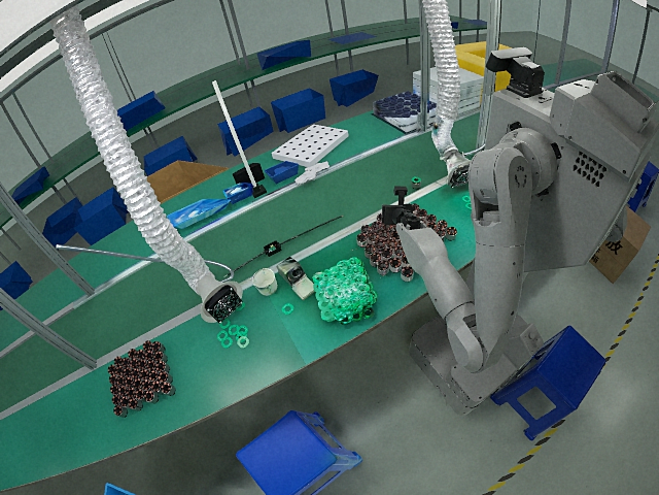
**Question:** farther from camera: the foam tray at (316, 146) or the blue plastic stool at (286, 470)? Tell me briefly.
**Answer:** The foam tray, I'd say.

**Question:** farther from camera: the spot at pixel (380, 201) or the spot at pixel (367, 312)? Tell me briefly.
**Answer:** The spot at pixel (380, 201), I'd say.

**Question:** farther from camera: the spot at pixel (447, 130) or the silver flexible duct at (440, 34)? Tell me briefly.
**Answer:** The spot at pixel (447, 130), I'd say.

**Question:** farther from camera: the spot at pixel (356, 143) or the spot at pixel (428, 39)? Tell me briefly.
**Answer:** The spot at pixel (356, 143), I'd say.

